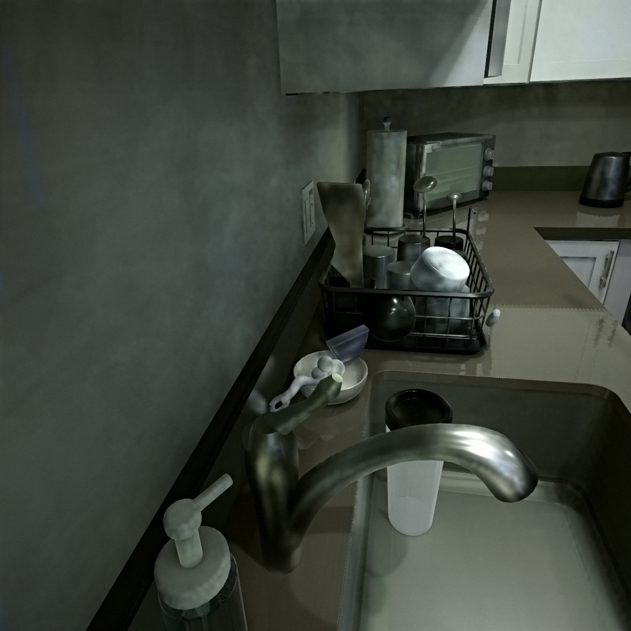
Between the soap dispenser near (x=195, y=599) and point (x=410, y=47), what's closest to the camera?
=> The soap dispenser near (x=195, y=599).
Could you work out the distance between point (x=410, y=47) and the tap near (x=315, y=402)?
=> 53.5cm.
Can you tell if the black dish rack near (x=411, y=319) is more than 30cm away from the camera? (Y/N)
=> Y.
Is the camera more than 21cm away from the tap near (x=315, y=402)? (Y/N)
=> Y.
